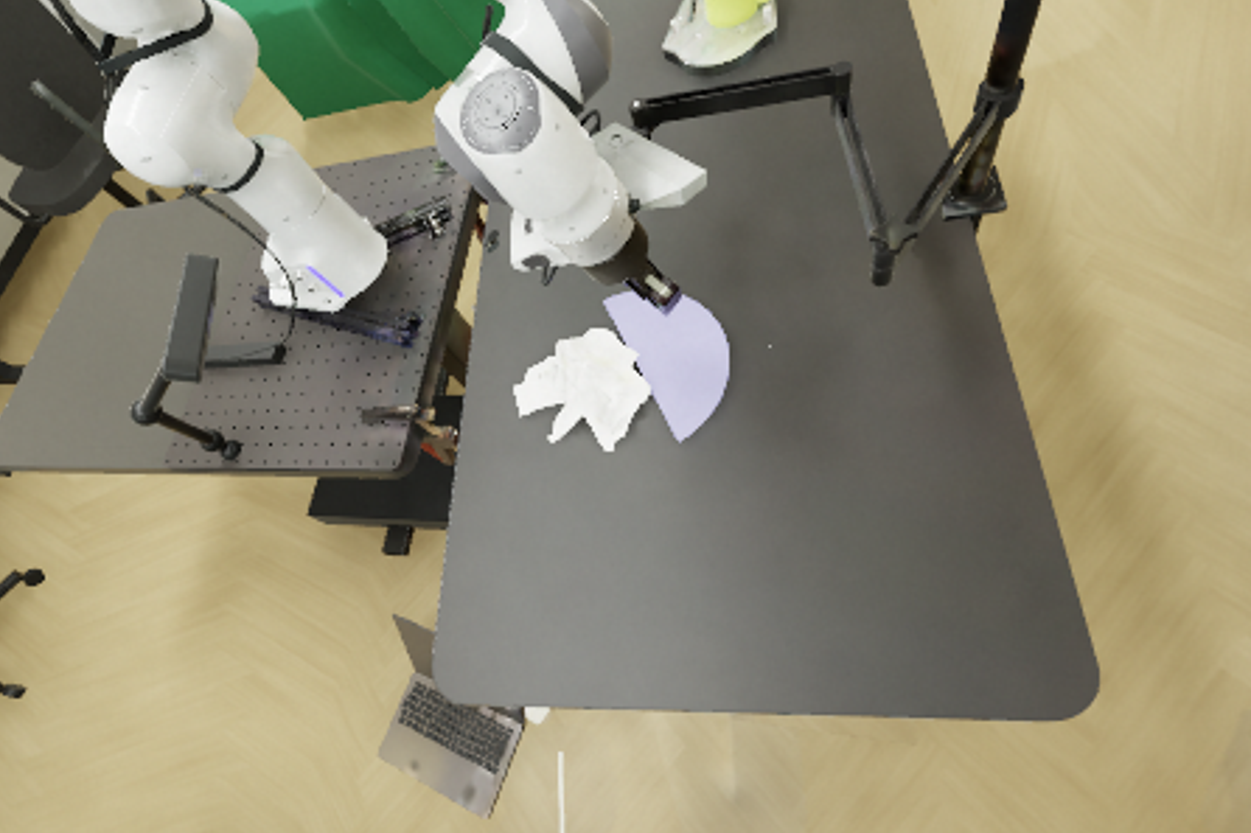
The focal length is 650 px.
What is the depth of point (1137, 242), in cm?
146.7
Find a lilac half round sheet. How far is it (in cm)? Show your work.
Position in the image: (697, 337)
Opposite edges: (639, 372), (720, 329)
Span in the image = √((720 - 639)² + (372 - 329)²) = 92 px
True span ≈ 12.2 cm
Depth = focal length · true span / span in the image = 650 · 12.2 / 92 = 86.2 cm
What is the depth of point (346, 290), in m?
1.036
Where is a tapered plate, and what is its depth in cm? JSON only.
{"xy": [697, 51], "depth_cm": 108.5}
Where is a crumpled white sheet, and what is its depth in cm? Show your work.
Position in the image: (596, 380)
Opposite edges: (552, 431), (624, 344)
Span in the image = √((624 - 552)² + (431 - 344)²) = 113 px
True span ≈ 15.6 cm
Depth = focal length · true span / span in the image = 650 · 15.6 / 113 = 89.7 cm
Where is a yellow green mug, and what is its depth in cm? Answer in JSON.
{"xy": [741, 1], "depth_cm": 105.0}
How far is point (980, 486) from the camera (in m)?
0.691
